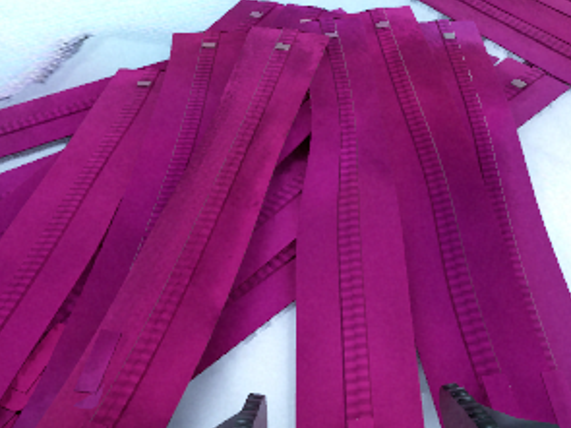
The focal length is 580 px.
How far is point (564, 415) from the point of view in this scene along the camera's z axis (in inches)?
5.43

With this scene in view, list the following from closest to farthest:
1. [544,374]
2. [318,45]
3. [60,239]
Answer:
[544,374] < [60,239] < [318,45]

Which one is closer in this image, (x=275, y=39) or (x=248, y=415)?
(x=248, y=415)

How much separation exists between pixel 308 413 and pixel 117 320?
0.187ft

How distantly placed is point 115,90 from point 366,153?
0.339ft

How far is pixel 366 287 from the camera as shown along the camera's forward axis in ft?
0.551

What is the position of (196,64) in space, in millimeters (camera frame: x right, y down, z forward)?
(-34, -57, 238)

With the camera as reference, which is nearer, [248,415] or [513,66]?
[248,415]

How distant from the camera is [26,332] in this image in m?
0.157

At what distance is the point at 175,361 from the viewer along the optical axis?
0.490 ft

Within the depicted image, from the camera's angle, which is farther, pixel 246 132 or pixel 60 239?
pixel 246 132

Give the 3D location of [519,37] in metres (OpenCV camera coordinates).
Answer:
(0.101, -0.074, 0.257)

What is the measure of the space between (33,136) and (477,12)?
0.642 feet

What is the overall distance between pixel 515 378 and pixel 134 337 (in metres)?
0.101

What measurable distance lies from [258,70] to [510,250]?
115 millimetres

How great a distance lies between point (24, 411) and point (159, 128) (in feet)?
0.344

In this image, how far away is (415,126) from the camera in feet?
0.691

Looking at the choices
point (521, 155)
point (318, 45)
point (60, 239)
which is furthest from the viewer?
point (318, 45)

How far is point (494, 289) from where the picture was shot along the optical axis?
0.165m

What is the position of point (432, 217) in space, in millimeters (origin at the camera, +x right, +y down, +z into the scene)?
(47, 2, 184)

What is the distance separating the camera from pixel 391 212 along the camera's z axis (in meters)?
0.185

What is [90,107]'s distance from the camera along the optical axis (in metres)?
0.239

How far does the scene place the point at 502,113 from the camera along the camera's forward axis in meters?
0.218
